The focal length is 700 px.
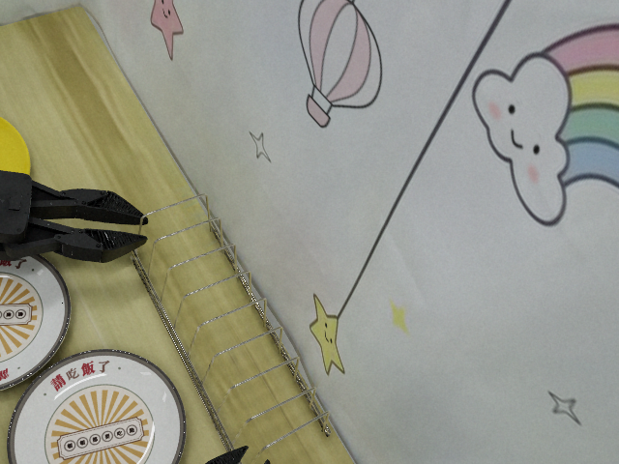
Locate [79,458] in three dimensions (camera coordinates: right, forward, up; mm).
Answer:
(-238, 724, -235)

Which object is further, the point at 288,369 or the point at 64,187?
the point at 64,187

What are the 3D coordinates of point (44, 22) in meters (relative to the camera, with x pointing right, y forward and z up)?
(-0.382, 1.010, 0.302)

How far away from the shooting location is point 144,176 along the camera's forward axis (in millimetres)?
911

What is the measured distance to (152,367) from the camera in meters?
0.770

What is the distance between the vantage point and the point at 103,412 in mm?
751

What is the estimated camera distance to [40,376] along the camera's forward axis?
0.742 metres

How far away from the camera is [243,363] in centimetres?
80.9

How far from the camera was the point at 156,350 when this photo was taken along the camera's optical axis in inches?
31.46

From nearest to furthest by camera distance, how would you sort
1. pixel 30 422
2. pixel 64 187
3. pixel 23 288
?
1. pixel 30 422
2. pixel 23 288
3. pixel 64 187

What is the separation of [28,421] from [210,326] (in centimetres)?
21.8

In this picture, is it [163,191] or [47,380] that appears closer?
[47,380]

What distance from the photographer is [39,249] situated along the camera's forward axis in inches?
29.06

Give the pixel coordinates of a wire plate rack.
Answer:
(214, 230)

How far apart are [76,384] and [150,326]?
103 mm

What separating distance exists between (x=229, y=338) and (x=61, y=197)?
24.8 cm

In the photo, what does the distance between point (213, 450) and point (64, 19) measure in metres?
0.656

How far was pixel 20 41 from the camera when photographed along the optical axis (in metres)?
0.985
